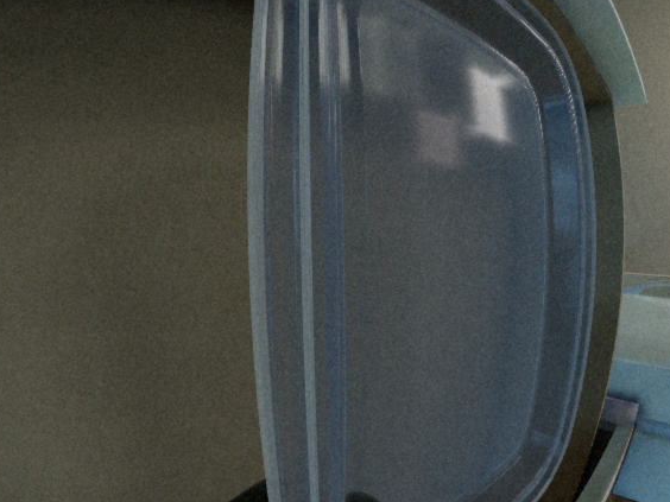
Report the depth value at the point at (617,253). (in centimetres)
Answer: 19.9 centimetres.
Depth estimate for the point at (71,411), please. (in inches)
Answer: 3.8 inches.
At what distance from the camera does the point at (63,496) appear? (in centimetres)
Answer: 8.8 centimetres.
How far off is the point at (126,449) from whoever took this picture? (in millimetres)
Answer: 108 millimetres.
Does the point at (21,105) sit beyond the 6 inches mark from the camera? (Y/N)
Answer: N.
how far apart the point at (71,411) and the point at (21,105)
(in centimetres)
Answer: 11.7 centimetres.
